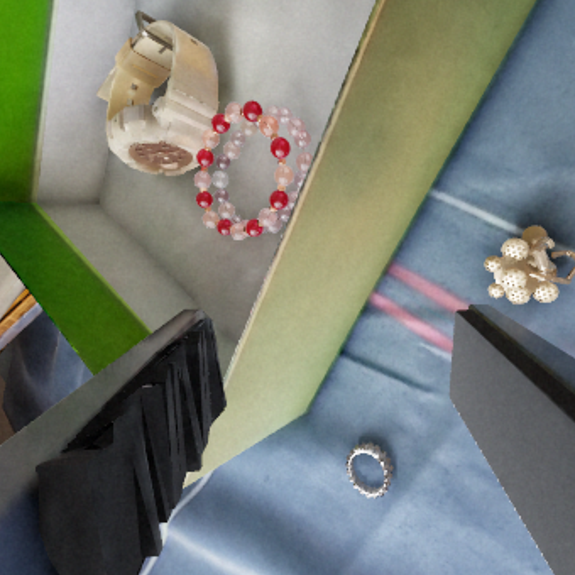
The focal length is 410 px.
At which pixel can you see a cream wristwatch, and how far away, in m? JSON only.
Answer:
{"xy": [158, 134], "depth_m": 0.183}

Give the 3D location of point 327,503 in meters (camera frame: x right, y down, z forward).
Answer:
(0.020, 0.105, 0.190)

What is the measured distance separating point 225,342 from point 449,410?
115 mm

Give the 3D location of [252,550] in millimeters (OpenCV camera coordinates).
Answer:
(-17, 142, 213)

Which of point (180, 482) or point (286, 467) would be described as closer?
point (180, 482)

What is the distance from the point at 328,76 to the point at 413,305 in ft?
0.31

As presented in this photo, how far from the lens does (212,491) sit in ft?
0.81

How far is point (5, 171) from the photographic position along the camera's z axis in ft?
0.79

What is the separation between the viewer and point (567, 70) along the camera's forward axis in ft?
0.38

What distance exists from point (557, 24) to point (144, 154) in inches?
6.60

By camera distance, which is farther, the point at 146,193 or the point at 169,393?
the point at 146,193

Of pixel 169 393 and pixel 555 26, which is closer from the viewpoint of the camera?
pixel 169 393

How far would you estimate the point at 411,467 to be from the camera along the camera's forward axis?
156mm

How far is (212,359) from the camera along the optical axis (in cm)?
7.7

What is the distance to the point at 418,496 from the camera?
15.5 centimetres

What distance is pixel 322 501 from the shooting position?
192 millimetres

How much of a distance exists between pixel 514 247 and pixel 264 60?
0.13 m

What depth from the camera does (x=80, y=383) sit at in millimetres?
329
